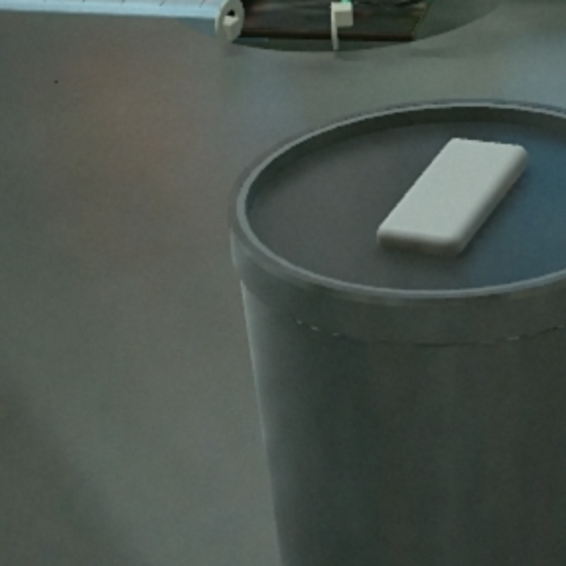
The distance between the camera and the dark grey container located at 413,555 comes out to 73.3 centimeters.
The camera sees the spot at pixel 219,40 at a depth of 106.2 centimeters.
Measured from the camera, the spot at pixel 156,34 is 108.1 centimeters away.
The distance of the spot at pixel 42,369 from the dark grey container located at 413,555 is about 20.5 centimeters.
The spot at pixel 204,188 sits 99.7 centimeters from the camera.
